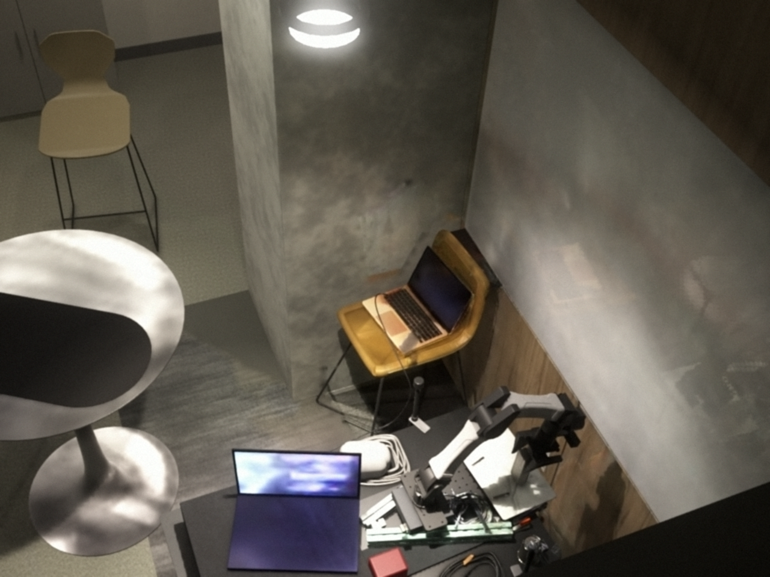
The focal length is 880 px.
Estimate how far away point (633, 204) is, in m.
2.413
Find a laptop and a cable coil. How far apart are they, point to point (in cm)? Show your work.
Laptop: pixel (275, 526), depth: about 249.1 cm
Cable coil: pixel (470, 559), depth: about 257.8 cm
Difference across the image: about 57.3 cm
Depth difference = 257.8 - 249.1 = 8.7 cm
Distance = sqrt(difference across the image^2 + depth difference^2) = sqrt(57.3^2 + 8.7^2) = 58.0 cm
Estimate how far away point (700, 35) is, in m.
1.999
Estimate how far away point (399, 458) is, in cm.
282.3
